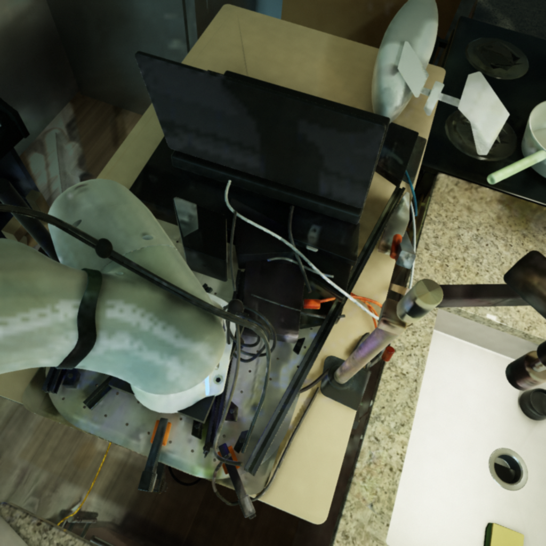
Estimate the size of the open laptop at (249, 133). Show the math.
Actual span ≈ 39.9 cm
Endpoints: (153, 104), (374, 171)
Apparent span = √((374 - 153)² + (171 - 104)²) = 231 px
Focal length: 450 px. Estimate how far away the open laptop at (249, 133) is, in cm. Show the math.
Distance = focal length · actual span / apparent span = 450 · 39.9 / 231 = 77.7 cm
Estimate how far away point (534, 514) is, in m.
0.965
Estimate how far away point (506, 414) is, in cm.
106.6
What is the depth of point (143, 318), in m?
0.390
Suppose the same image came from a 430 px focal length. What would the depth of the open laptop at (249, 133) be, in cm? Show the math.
Distance = focal length · actual span / apparent span = 430 · 39.9 / 231 = 74.3 cm
